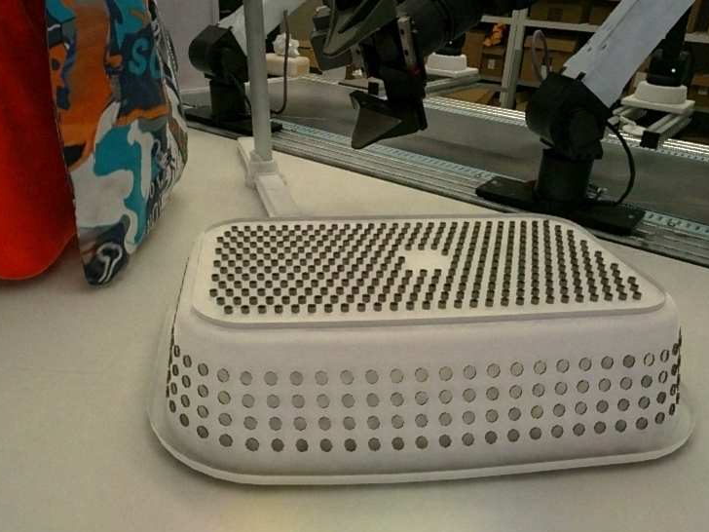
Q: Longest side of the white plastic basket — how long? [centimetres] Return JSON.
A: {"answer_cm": 31.4}
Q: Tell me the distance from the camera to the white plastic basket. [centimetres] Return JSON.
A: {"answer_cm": 34.3}
